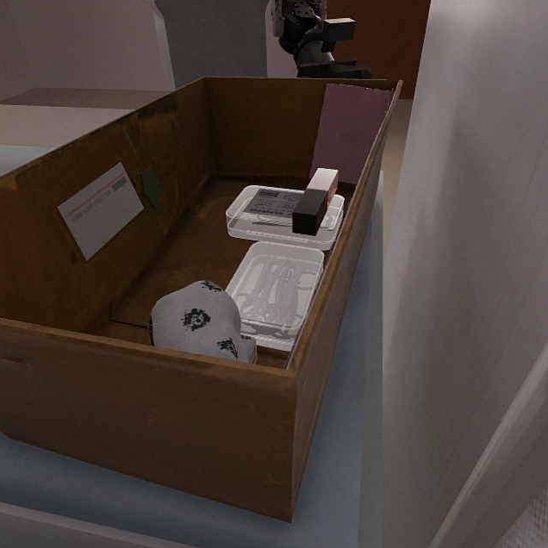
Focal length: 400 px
point [250, 393] camera range:
10.2 centimeters
point [108, 457] range from camera:
17.4 centimeters
point [314, 158] z distance from camera:
38.0 centimeters
Euclidean distance point [208, 89] to point [123, 468]:
33.5 centimeters
distance camera to point [123, 468]:
17.8 centimeters
